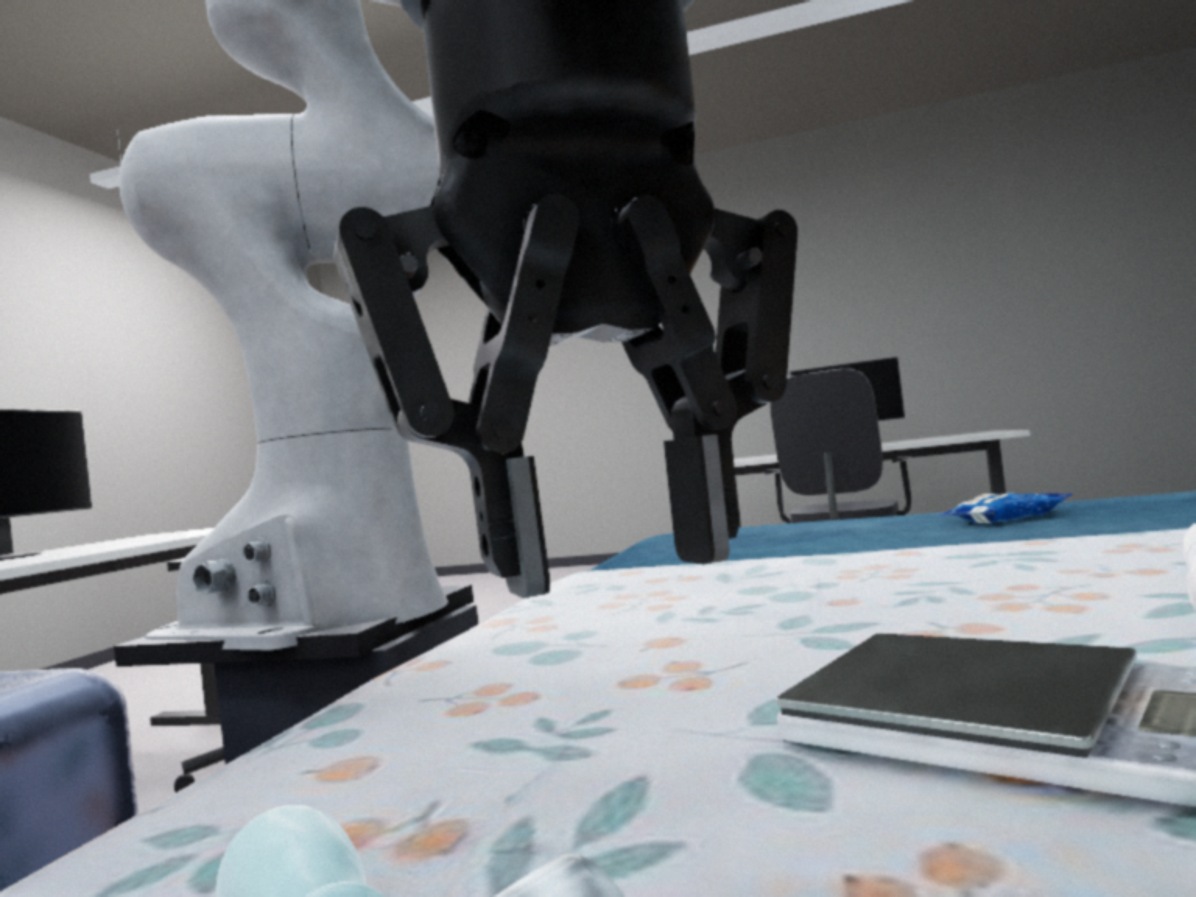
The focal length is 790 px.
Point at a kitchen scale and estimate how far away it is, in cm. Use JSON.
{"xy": [910, 685], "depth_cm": 27.7}
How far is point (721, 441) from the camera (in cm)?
23.4
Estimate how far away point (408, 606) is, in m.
0.566
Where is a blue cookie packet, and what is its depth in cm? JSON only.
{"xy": [991, 511], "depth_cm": 75.9}
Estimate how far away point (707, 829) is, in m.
0.225
